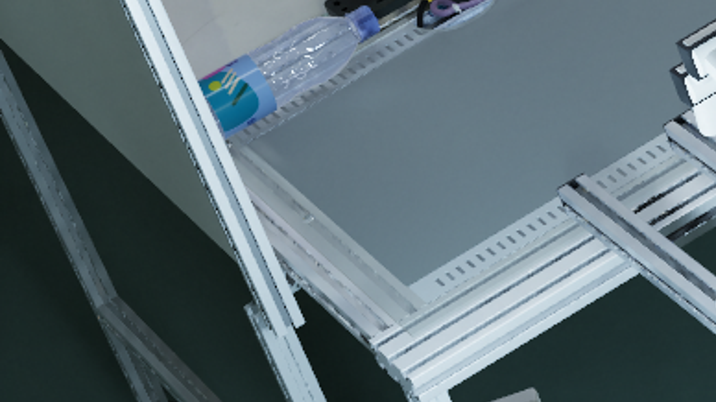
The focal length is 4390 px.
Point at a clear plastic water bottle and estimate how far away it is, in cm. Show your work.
Pixel: (275, 76)
Edge pixels: (267, 44), (296, 95)
Apparent size = sqrt((296 - 267)^2 + (95 - 44)^2) = 59 px
True size: about 5.7 cm
Distance = focal length * true size / apparent size = 4390 * 5.7 / 59 = 424.1 cm
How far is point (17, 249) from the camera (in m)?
5.784
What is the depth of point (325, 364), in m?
5.334
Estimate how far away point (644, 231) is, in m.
3.852
